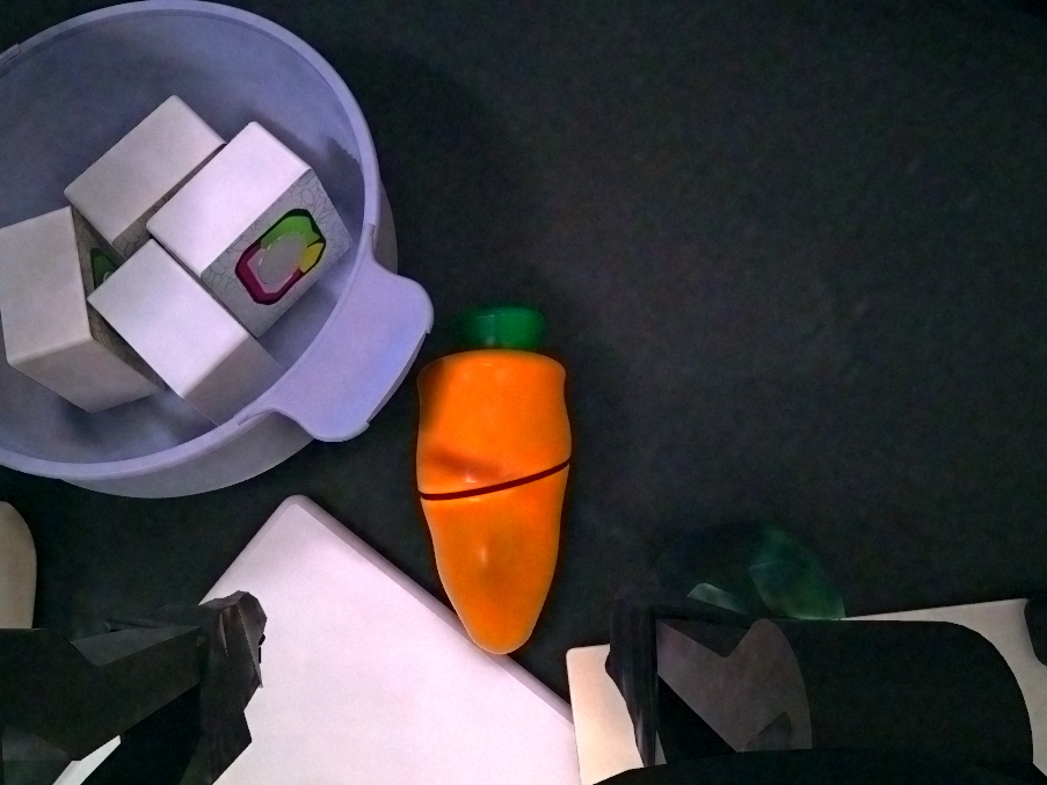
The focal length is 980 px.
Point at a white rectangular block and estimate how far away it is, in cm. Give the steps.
Pixel: (187, 360)
Opposite edges: (152, 368), (220, 303)
Span in pixels = sqrt((220 - 152)^2 + (368 - 303)^2) = 94 px
True span ≈ 2.1 cm
Distance from the camera = focal length * true span / span in pixels = 980 * 2.1 / 94 = 21.9 cm
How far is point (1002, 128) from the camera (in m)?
0.257
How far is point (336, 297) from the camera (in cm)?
26.2
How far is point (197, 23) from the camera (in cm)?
23.9
